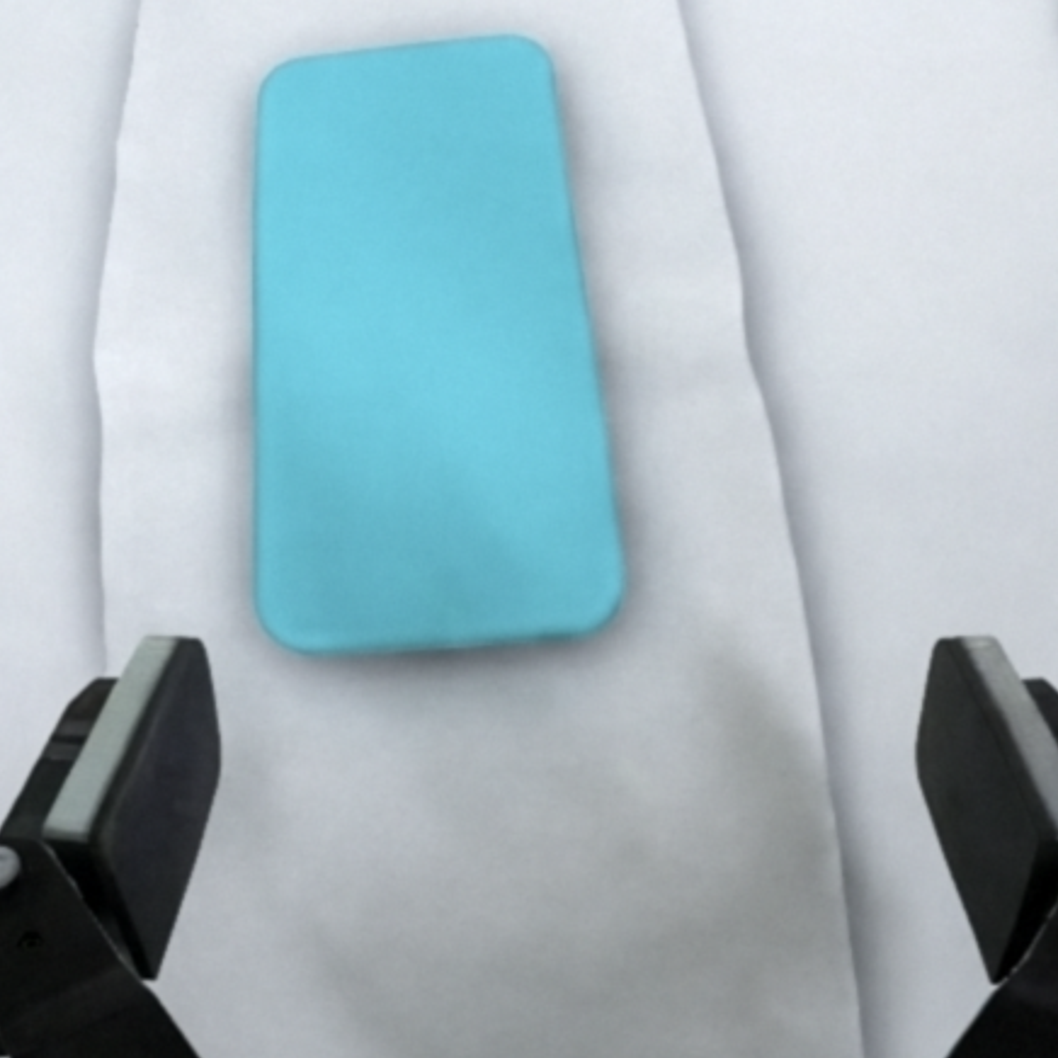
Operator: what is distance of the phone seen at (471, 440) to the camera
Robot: 22.5 cm
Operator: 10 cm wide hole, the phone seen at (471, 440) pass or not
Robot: yes
